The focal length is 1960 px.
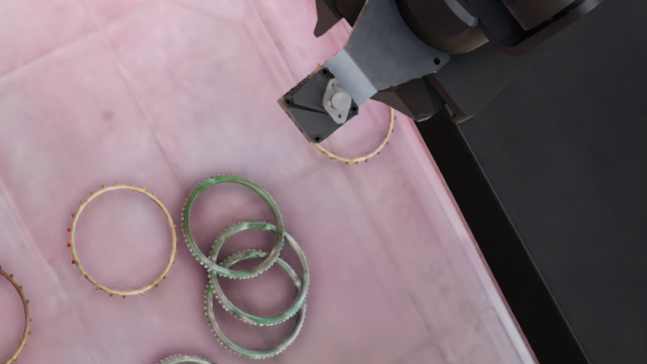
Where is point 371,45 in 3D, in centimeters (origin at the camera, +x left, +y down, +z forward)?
(-2.1, -6.1, 88.4)

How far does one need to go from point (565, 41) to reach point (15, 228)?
51.1 centimetres

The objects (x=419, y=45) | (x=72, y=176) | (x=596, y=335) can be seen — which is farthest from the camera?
(x=596, y=335)

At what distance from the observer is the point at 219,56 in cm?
101.2

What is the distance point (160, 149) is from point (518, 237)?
37.8cm

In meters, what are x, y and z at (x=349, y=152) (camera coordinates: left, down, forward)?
(-0.014, -0.015, 1.034)

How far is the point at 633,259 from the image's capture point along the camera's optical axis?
52.43 inches

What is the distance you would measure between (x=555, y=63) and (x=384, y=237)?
1.120 ft

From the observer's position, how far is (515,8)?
0.835 m

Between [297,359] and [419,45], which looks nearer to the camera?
[419,45]

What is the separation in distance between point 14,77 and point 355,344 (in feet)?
0.732

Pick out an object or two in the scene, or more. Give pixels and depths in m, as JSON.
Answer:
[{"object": "thin gold bangle", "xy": [387, 134], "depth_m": 1.041}]

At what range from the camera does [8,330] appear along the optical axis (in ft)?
3.101

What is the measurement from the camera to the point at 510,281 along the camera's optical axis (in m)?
1.336

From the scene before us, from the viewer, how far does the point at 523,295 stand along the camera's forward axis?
4.364ft

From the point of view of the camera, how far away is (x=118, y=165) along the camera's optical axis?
0.981m

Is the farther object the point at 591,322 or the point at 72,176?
the point at 591,322

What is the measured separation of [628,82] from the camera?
135.4 cm
